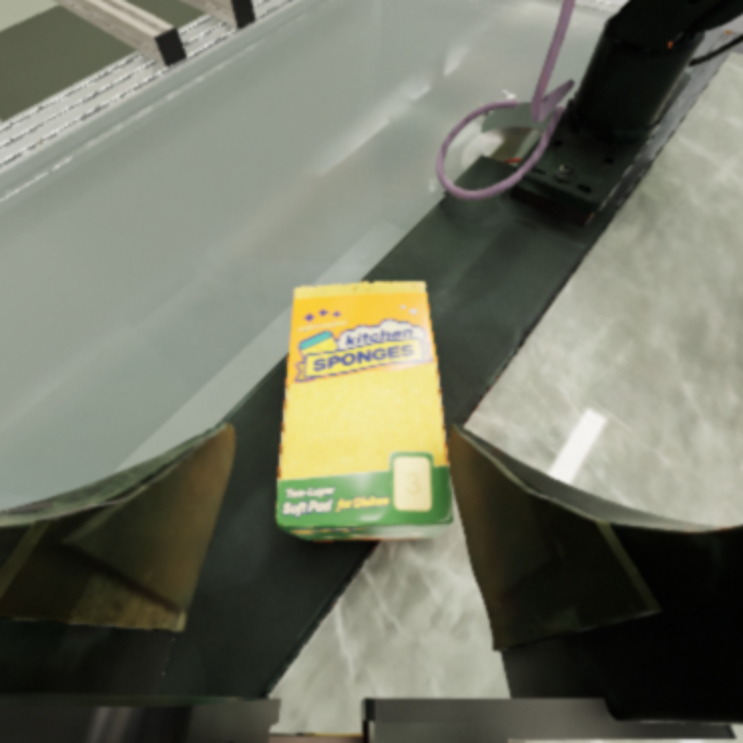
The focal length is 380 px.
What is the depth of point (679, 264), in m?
0.276
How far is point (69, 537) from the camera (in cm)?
6.4
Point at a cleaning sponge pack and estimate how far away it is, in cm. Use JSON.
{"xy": [382, 468], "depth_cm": 15.6}
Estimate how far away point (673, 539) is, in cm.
4.9
